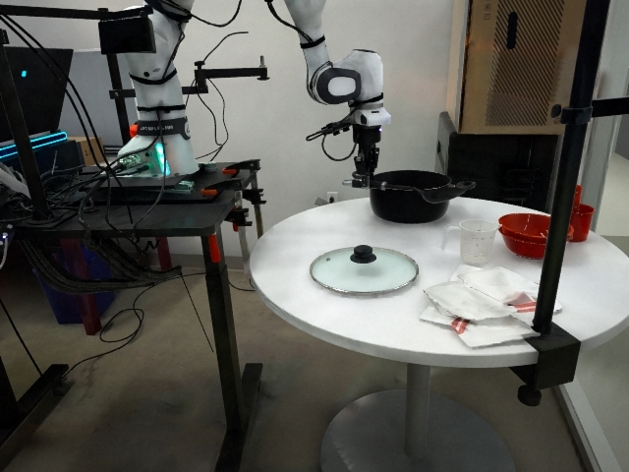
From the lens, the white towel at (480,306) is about 2.7 feet away.
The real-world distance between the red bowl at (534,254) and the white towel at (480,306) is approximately 1.0 feet.
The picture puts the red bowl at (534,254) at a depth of 3.4 feet.
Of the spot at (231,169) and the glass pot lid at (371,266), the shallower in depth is the glass pot lid at (371,266).
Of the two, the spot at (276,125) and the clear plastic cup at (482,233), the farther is the spot at (276,125).
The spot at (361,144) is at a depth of 3.9 feet.
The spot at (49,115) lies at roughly 4.2 feet from the camera.
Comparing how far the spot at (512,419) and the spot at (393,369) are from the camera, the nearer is the spot at (512,419).
